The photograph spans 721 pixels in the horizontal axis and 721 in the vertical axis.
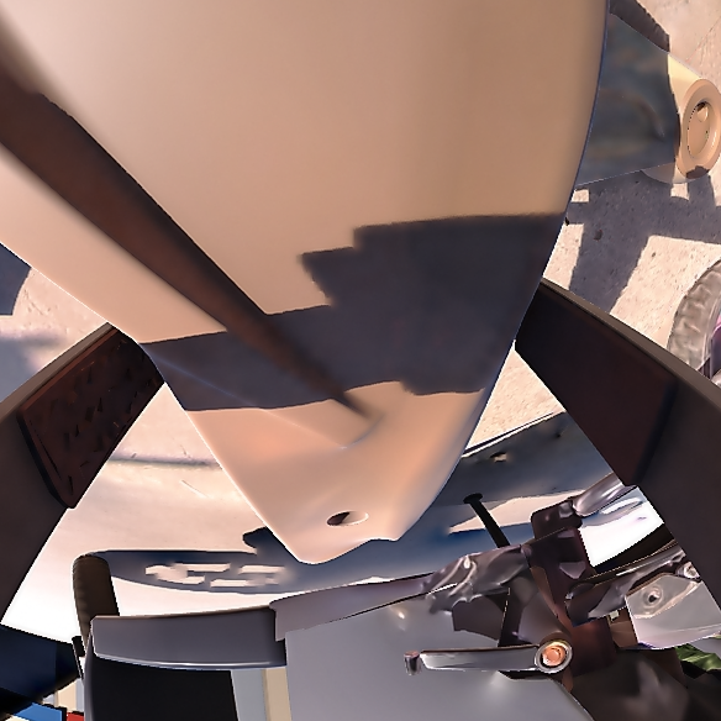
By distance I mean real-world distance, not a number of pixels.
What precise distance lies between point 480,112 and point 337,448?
0.077m

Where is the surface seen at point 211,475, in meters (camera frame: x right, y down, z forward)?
(-0.195, 0.151, 0.474)

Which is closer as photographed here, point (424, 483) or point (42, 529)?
point (42, 529)

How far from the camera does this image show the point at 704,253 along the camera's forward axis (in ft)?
1.067

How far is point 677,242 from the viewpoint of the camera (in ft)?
1.025

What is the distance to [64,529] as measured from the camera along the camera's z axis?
1.857 ft

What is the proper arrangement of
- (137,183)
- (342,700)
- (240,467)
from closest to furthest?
1. (137,183)
2. (240,467)
3. (342,700)

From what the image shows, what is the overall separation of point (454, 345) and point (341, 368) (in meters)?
0.023

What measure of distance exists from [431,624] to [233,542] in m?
0.501

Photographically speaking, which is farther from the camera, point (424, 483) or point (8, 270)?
point (8, 270)

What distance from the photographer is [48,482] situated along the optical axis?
4.6 centimetres

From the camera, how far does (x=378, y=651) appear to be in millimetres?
273

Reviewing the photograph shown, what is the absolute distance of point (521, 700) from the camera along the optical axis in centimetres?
19.3

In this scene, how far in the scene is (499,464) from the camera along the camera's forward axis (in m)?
0.578

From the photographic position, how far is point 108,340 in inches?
2.58

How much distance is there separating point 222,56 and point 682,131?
310 mm

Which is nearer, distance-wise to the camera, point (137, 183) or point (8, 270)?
point (137, 183)

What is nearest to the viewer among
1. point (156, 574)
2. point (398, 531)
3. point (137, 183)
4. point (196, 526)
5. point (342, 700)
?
point (137, 183)

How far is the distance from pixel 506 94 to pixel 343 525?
150mm

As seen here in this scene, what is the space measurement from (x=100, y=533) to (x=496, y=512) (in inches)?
31.44

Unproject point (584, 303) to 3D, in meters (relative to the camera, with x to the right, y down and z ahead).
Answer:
(0.046, -0.012, 0.071)

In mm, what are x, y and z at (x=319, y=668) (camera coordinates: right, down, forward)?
(-38, 288, 287)

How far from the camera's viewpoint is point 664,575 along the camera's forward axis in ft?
0.664
